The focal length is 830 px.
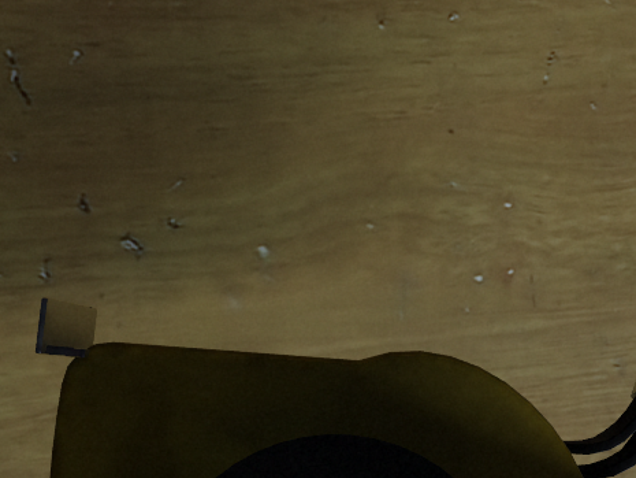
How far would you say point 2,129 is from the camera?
254 mm

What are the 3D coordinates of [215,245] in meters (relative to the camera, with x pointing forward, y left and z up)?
(0.248, 0.029, -0.002)

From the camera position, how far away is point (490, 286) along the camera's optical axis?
0.805ft

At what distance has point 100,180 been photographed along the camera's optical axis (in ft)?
0.82

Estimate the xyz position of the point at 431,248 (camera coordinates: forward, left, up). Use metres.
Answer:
(0.248, -0.034, -0.003)

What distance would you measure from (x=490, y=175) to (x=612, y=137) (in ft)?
0.14

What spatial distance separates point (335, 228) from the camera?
24.9cm

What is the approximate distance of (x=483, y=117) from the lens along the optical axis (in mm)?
258

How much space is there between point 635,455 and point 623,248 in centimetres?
16.7

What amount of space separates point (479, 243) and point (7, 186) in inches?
5.40

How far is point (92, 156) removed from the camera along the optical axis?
0.829ft

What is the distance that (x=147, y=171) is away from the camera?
252 millimetres

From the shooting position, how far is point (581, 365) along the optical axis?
0.24m

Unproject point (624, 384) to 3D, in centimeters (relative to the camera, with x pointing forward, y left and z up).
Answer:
(23.8, -9.1, -4.3)

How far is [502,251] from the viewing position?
0.813 feet

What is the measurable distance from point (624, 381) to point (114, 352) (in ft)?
0.62
